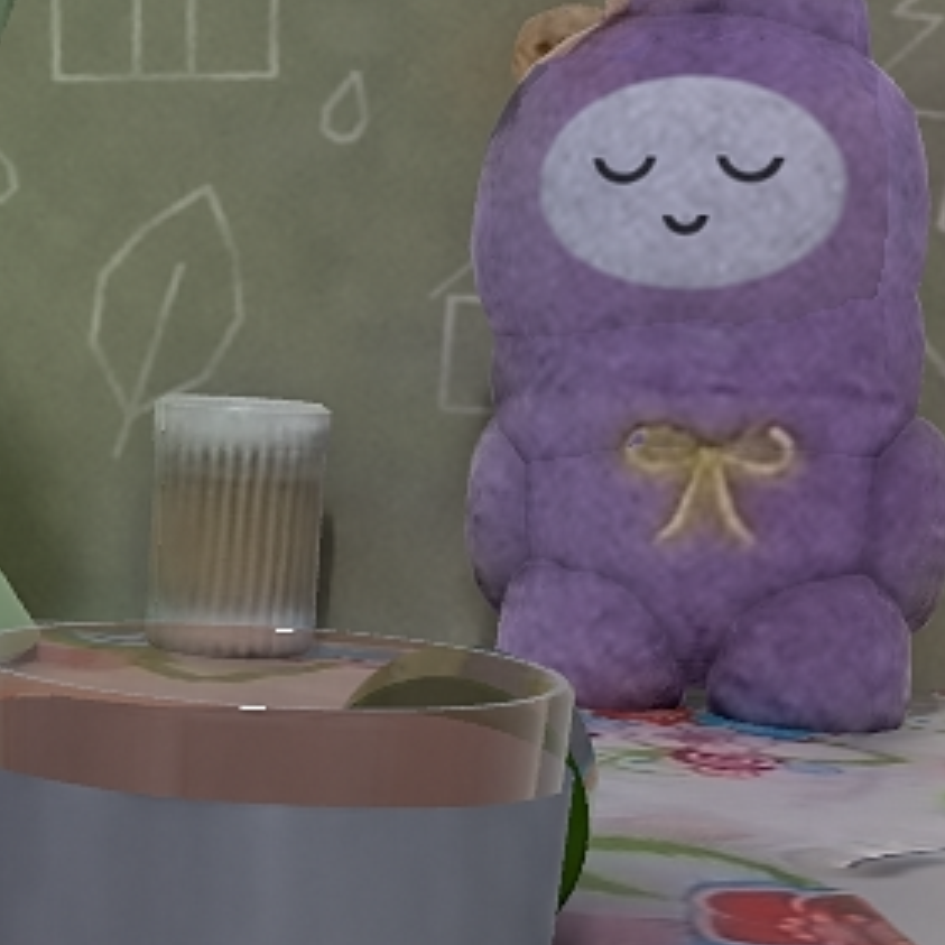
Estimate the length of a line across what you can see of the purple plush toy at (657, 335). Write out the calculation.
Actual size ≈ 12.3 cm
Edge pixels: (491, 332), (923, 342)
Size in the image = √((923 − 491)² + (342 − 332)²) = 432 px
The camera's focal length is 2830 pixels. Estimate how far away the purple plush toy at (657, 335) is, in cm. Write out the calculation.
Distance = focal length × actual size / size in the image = 2830 × 12.3 / 432 = 80.6 cm
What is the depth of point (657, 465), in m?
0.801
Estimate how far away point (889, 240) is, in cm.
78.7
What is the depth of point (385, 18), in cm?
91.8
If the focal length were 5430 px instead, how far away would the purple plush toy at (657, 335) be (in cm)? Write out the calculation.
Distance = focal length × actual size / size in the image = 5430 × 12.3 / 432 = 154.6 cm
